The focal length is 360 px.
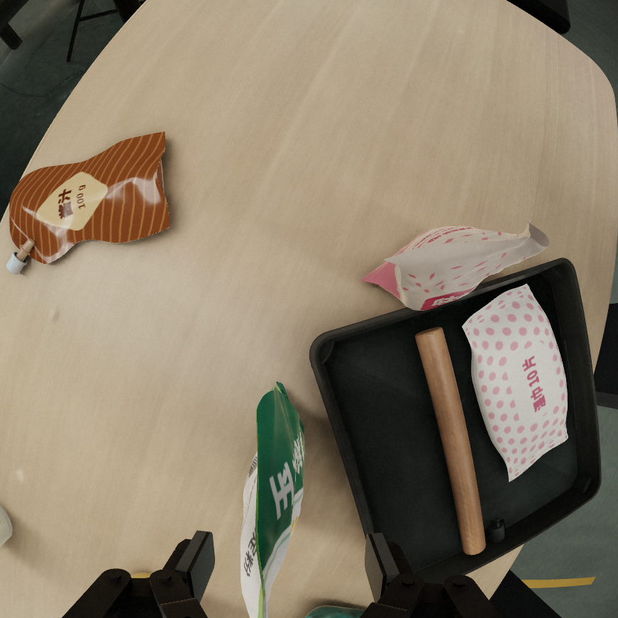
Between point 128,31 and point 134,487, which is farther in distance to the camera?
point 128,31

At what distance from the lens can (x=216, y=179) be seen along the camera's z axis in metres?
0.309

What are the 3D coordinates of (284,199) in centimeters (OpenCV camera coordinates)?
(-2.1, -9.8, 31.3)

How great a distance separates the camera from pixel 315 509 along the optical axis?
11.79 inches

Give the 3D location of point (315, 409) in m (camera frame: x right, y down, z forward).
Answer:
(0.006, 0.087, 0.305)

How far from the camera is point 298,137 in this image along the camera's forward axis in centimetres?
31.8

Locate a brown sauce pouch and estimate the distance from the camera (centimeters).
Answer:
(133,189), 27.6 centimeters

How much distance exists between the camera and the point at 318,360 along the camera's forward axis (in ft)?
0.913

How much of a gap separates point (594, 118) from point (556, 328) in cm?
34.0

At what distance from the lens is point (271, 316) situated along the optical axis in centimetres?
30.6

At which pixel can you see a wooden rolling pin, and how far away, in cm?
(459, 482), 28.6 cm

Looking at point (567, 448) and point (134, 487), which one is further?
point (567, 448)

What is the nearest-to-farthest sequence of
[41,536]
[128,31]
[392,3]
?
[41,536] → [128,31] → [392,3]

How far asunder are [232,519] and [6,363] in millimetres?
277

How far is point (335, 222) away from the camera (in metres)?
0.316

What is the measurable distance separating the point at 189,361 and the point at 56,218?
0.630 ft

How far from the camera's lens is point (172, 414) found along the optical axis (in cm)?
29.4

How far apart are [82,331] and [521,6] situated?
1.427 metres

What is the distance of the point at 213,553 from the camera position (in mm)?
142
